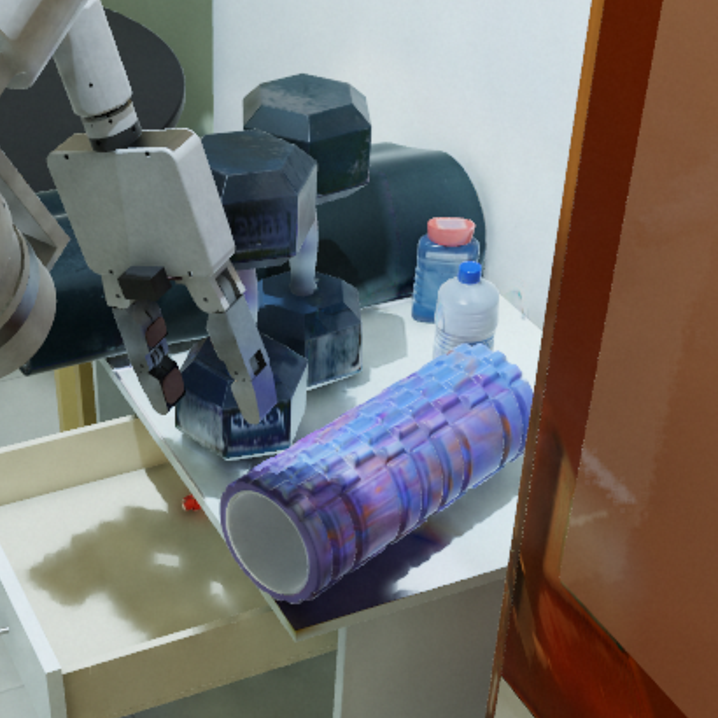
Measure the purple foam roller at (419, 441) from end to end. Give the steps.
Actual size ≈ 35.7 cm
Opposite edges: (238, 563), (523, 373)
Size in pixels = √((523 - 238)² + (563 - 373)²) = 343 px
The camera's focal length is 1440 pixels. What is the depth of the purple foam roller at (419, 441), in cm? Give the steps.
Depth = focal length × actual size / size in pixels = 1440 × 35.7 / 343 = 149.9 cm
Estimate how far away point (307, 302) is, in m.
1.621
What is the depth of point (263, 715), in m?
2.348
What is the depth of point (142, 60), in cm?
238.9
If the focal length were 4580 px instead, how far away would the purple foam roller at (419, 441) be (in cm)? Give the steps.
Depth = focal length × actual size / size in pixels = 4580 × 35.7 / 343 = 476.7 cm
